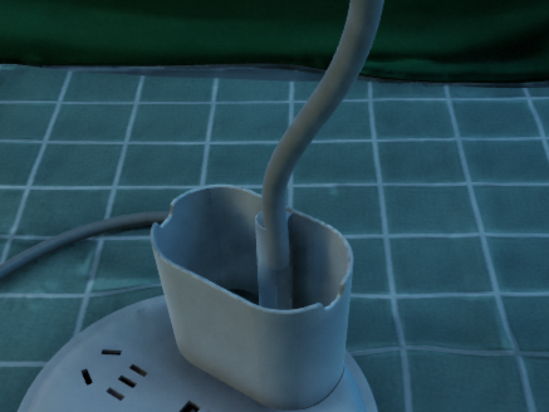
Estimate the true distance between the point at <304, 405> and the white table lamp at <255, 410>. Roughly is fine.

2 cm

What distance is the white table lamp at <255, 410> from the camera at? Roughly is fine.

26 cm

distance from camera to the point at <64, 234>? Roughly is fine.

37 cm

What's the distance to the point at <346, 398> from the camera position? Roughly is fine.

27 cm

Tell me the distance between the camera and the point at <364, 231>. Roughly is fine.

38 cm

